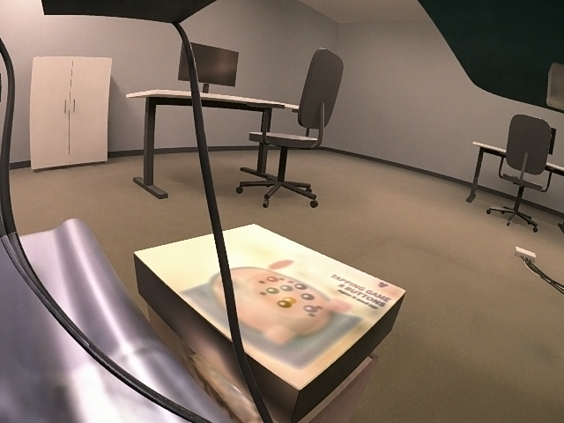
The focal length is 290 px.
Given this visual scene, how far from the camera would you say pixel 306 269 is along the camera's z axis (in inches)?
13.38

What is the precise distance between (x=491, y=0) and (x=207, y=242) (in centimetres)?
38.1

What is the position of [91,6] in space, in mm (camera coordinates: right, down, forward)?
(-197, -212, 204)

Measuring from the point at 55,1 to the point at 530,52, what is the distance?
0.414 m

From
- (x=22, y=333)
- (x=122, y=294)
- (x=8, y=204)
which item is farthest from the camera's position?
(x=122, y=294)

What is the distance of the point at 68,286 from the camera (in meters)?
0.327

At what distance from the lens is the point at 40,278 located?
32.7cm

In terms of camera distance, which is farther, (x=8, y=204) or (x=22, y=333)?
(x=22, y=333)

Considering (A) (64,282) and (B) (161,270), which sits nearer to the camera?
(B) (161,270)

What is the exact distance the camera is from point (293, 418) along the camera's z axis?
18.7 cm

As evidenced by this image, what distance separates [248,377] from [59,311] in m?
0.133

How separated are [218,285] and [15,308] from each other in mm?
244

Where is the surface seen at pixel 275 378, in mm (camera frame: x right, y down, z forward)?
(-5, 121, 187)

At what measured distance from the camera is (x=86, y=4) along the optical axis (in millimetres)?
196

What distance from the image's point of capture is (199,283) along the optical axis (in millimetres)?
284

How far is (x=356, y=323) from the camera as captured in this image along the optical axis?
0.815ft

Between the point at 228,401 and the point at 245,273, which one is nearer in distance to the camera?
the point at 228,401

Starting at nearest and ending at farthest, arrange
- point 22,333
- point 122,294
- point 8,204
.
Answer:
point 8,204 → point 22,333 → point 122,294

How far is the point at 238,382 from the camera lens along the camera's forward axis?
8.75 inches

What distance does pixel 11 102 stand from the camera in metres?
0.157

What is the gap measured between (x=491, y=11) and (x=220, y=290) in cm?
31.5

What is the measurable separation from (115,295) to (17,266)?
0.712 ft

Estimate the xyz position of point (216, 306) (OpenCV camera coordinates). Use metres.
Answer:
(-0.060, 0.086, 0.253)
